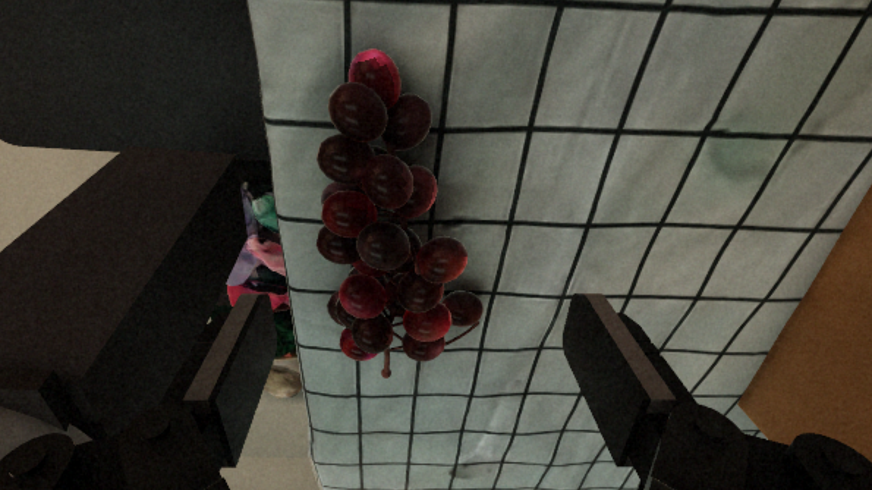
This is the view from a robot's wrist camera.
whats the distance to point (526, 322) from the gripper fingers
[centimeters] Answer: 14.3
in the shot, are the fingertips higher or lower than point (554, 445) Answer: higher
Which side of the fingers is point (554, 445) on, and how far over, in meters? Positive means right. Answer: 0.116
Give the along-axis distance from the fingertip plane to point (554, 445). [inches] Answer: 4.3
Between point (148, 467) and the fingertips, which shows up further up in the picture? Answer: the fingertips
